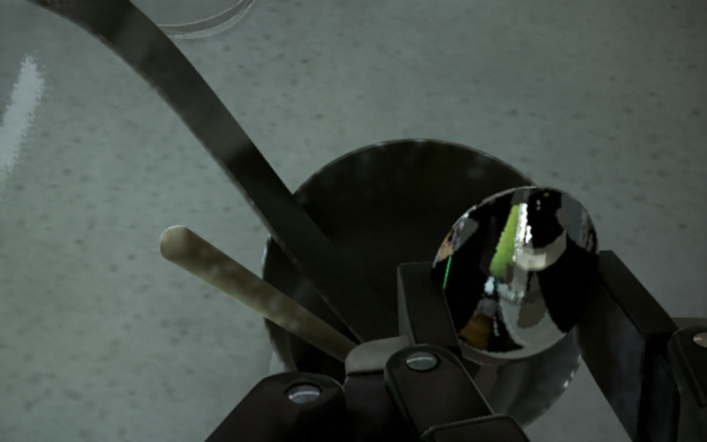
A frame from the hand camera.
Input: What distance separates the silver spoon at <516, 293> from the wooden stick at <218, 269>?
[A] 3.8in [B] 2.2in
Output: B
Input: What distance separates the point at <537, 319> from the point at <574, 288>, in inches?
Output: 0.4in
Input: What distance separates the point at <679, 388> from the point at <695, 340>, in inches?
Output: 0.4in
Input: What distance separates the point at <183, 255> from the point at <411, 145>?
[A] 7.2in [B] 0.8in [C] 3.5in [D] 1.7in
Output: C
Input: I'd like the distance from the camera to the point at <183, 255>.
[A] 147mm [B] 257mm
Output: A
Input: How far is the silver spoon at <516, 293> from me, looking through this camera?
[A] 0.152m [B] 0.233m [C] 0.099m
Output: A
